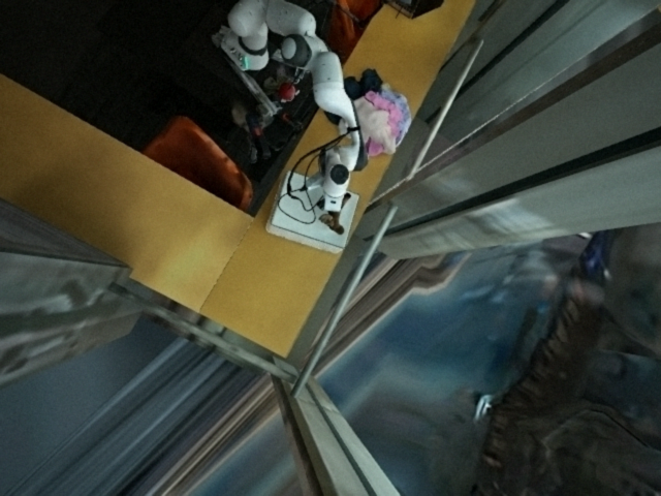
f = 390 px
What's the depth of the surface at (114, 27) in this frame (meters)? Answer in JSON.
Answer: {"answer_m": 1.82}
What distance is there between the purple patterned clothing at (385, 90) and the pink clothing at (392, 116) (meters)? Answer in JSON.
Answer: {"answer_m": 0.14}
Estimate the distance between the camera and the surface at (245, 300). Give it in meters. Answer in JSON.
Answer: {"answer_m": 1.84}
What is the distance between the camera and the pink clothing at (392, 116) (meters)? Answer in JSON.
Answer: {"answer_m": 1.99}
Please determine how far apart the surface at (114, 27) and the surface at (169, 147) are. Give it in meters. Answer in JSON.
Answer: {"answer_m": 0.57}
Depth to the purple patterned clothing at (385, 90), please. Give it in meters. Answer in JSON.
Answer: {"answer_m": 2.01}
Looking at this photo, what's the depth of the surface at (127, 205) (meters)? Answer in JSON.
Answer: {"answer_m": 1.77}
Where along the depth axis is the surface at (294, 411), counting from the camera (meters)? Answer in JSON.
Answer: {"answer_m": 1.45}
